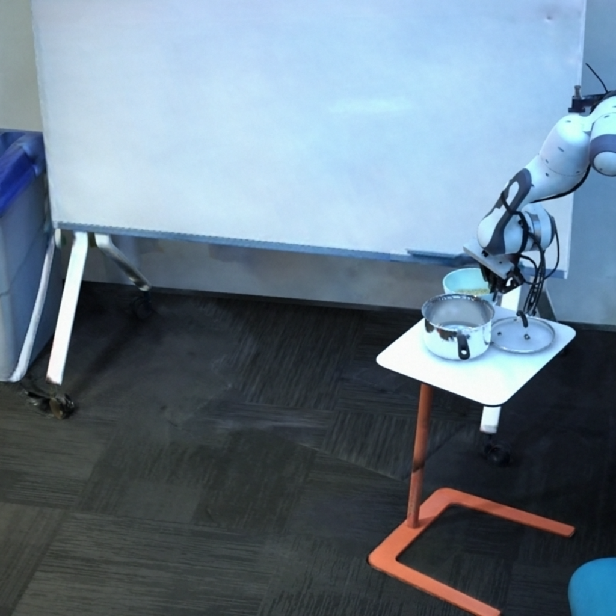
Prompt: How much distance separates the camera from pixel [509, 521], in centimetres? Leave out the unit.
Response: 470

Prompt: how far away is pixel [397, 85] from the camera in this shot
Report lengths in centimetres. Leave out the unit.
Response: 478

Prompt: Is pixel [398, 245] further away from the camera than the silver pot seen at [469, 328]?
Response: Yes

